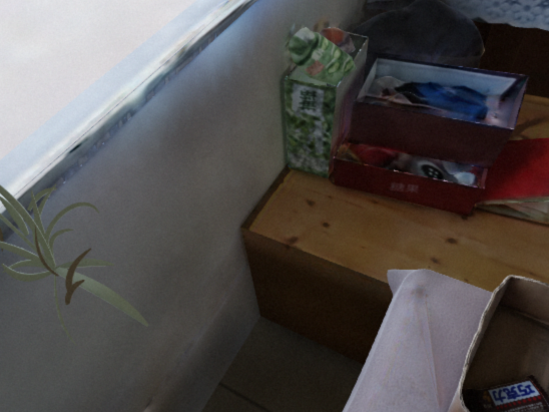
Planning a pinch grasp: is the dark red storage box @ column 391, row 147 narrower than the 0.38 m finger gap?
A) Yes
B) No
A
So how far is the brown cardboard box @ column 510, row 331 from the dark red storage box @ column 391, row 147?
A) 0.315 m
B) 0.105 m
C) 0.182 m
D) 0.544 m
D
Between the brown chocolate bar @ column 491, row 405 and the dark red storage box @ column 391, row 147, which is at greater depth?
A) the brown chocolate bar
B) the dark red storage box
B
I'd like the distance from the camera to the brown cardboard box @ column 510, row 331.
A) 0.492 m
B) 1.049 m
A
